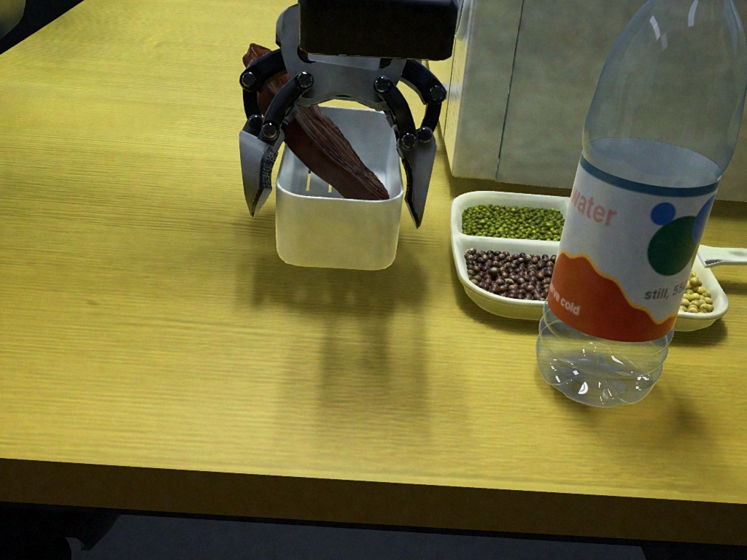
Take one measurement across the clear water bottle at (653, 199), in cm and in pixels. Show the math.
Real span ~ 6.1 cm
Edge pixels: (575, 174), (708, 218)
Span in pixels = sqrt((708 - 575)**2 + (218 - 174)**2) = 140 px
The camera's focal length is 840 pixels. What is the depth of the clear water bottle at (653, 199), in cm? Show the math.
Distance = focal length * real span / span in pixels = 840 * 6.1 / 140 = 36.6 cm
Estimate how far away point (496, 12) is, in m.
0.58
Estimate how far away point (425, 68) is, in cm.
46.6
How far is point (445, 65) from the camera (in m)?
0.73
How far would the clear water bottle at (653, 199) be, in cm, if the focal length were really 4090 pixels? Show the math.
Distance = focal length * real span / span in pixels = 4090 * 6.1 / 140 = 178.2 cm
